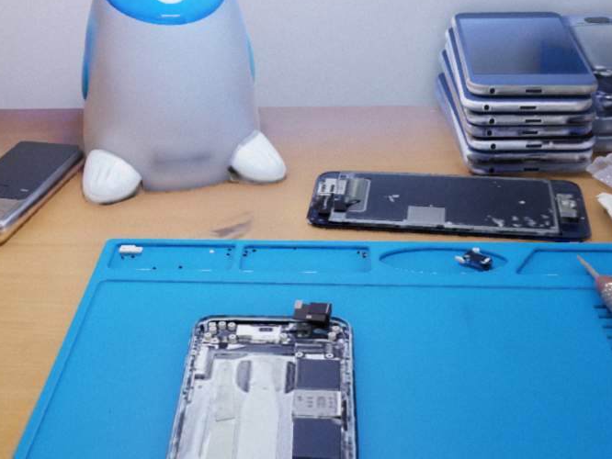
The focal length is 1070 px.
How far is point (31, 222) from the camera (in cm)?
56.0
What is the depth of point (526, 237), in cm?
51.2
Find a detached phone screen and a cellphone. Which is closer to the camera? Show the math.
Detached phone screen: at (459, 202), depth ≈ 54.4 cm
Cellphone: at (552, 50), depth ≈ 60.0 cm
Compare the depths: 54.4 < 60.0
Closer to the camera: detached phone screen
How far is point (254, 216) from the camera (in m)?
0.552
